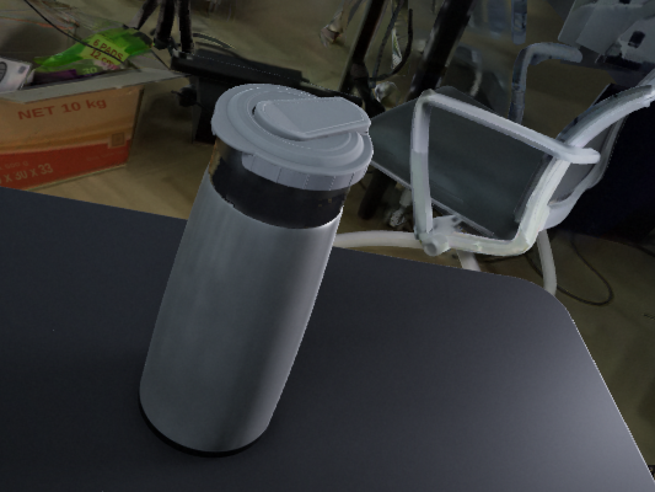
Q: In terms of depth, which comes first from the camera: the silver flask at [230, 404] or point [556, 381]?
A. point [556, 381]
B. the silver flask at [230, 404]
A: B.
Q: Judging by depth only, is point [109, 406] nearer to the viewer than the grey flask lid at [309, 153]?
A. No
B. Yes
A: A.
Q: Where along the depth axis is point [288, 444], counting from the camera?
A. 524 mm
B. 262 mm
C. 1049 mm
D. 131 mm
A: A.
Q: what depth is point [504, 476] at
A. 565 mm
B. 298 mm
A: A.
